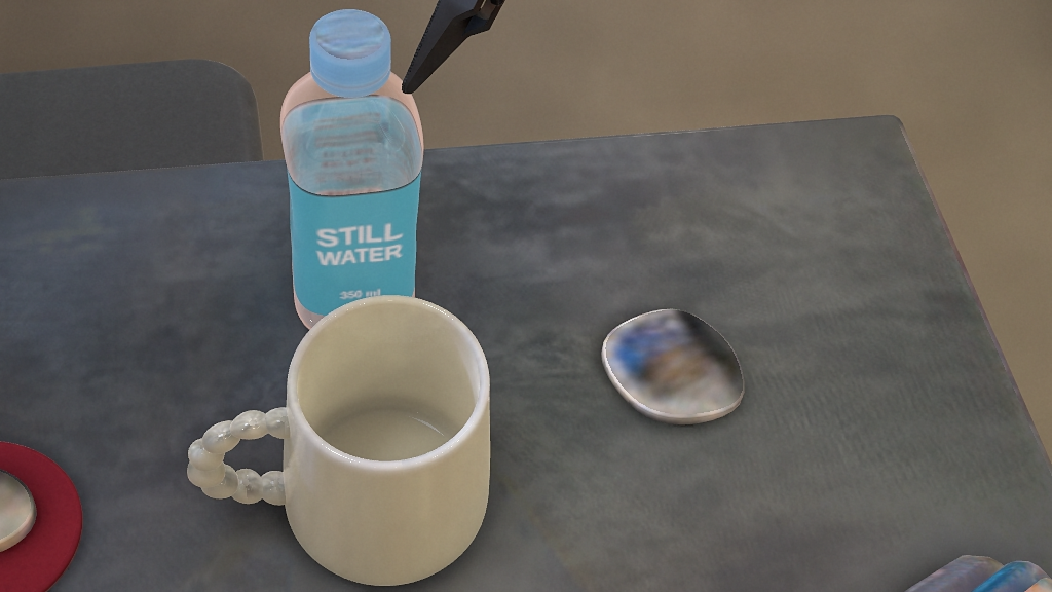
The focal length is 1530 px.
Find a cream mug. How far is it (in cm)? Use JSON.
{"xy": [380, 484], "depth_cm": 58.1}
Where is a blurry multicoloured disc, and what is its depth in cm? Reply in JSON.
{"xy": [680, 386], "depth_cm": 70.7}
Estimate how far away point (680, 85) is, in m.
1.905
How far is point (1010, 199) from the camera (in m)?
1.834
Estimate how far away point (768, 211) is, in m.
0.785
